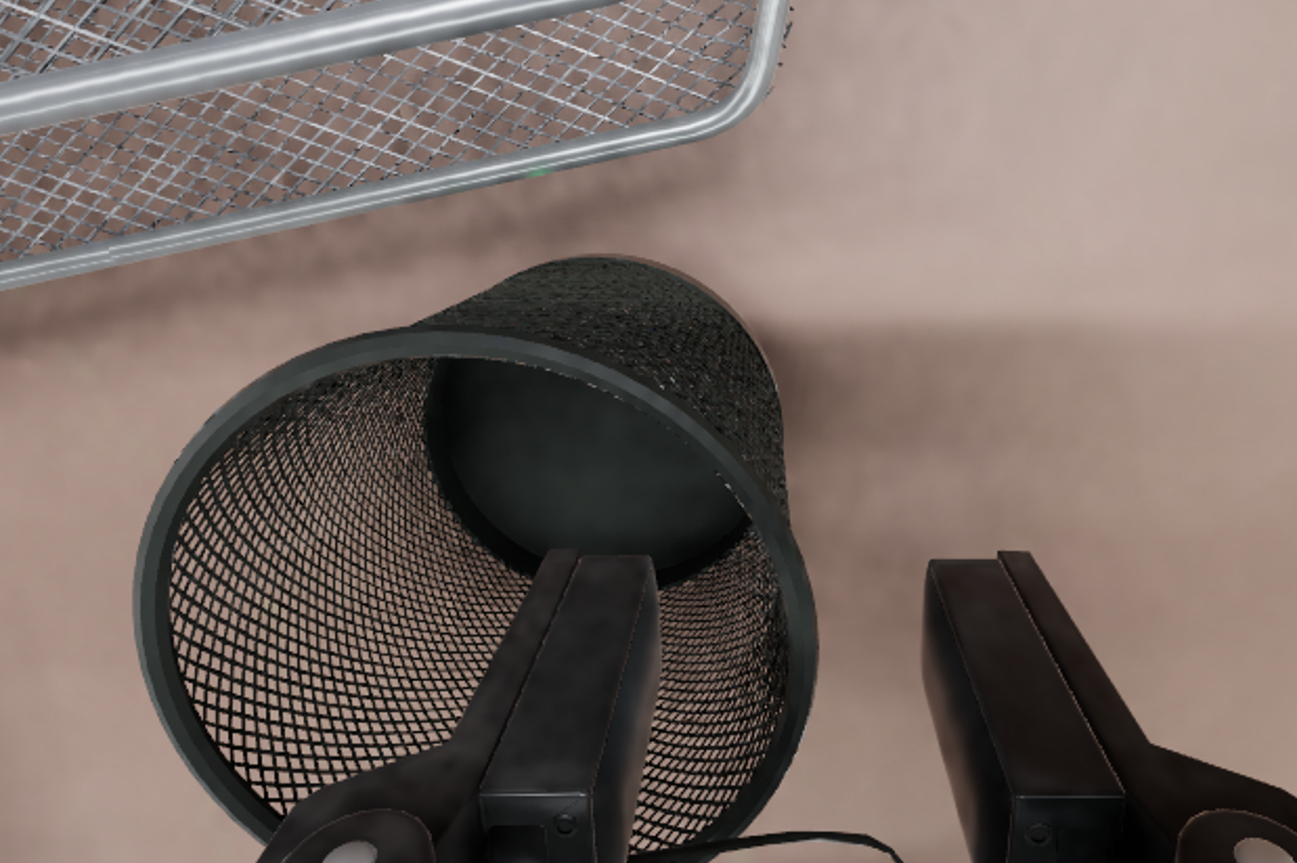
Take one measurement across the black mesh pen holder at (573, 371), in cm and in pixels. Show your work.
True size: about 8.7 cm
Edge pixels: (134, 636), (789, 523)
Size in the image = sqrt((789 - 134)^2 + (636 - 523)^2) = 665 px
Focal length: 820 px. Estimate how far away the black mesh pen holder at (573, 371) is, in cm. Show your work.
Distance from the camera = focal length * true size / size in the image = 820 * 8.7 / 665 = 10.7 cm
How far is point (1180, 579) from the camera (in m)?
0.213
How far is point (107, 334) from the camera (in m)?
0.195
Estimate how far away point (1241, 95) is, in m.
0.182
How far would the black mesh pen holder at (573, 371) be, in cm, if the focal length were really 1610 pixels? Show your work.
Distance from the camera = focal length * true size / size in the image = 1610 * 8.7 / 665 = 21.1 cm
